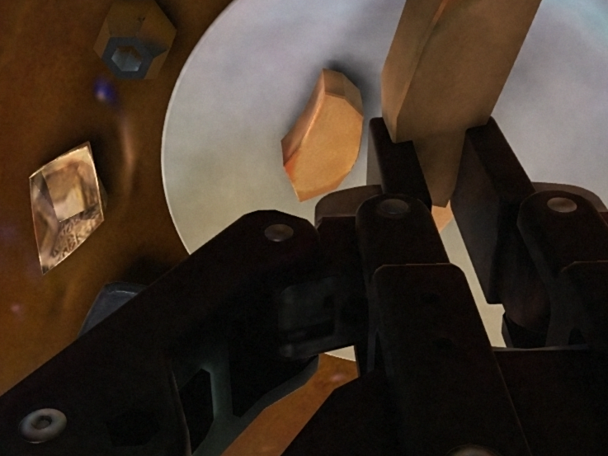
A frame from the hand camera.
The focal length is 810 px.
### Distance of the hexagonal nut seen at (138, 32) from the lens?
around 296 mm

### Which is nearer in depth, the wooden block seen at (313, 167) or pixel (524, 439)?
pixel (524, 439)

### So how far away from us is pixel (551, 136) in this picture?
around 339 mm

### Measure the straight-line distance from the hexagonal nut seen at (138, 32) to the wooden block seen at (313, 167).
around 86 mm

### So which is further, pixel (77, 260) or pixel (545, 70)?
pixel (77, 260)

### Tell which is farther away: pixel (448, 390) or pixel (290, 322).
pixel (290, 322)

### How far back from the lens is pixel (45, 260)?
around 373 mm

